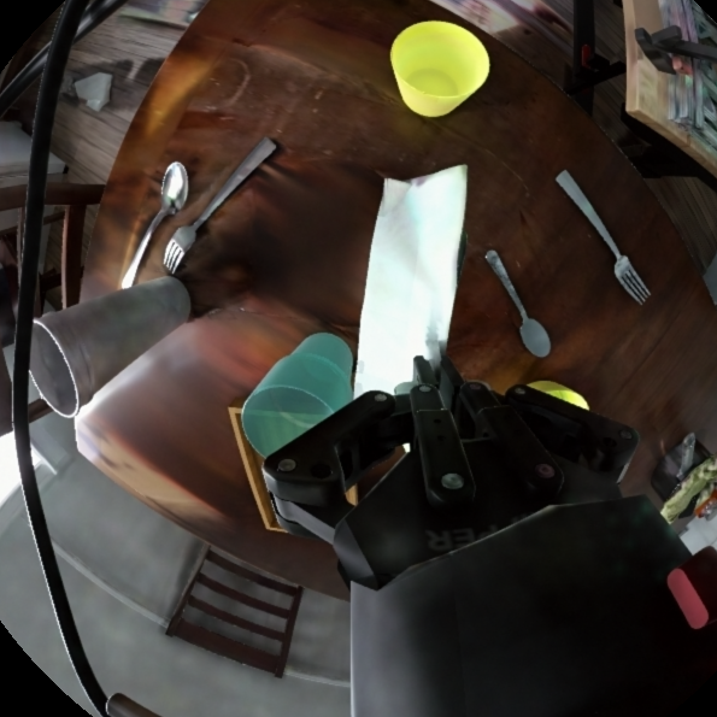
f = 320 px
Query: For the pot at [697, 453] and pixel [598, 212], which is farther from the camera? Tell me briefly.
Result: It would be the pot at [697, 453].
Query: I'd like to know the distance between the spoon at [176, 171] and the pot at [697, 453]. Tell me briefly.
Result: The distance is about 886 mm.
Query: What's the camera depth reading for the utensil at [262, 148]? Tell me briefly.
Result: The depth is 275 mm.
Query: I need the actual distance from the yellow cup at [438, 83] to the utensil at [262, 148], not the on-screen one. Tell me briefly.
Result: approx 192 mm
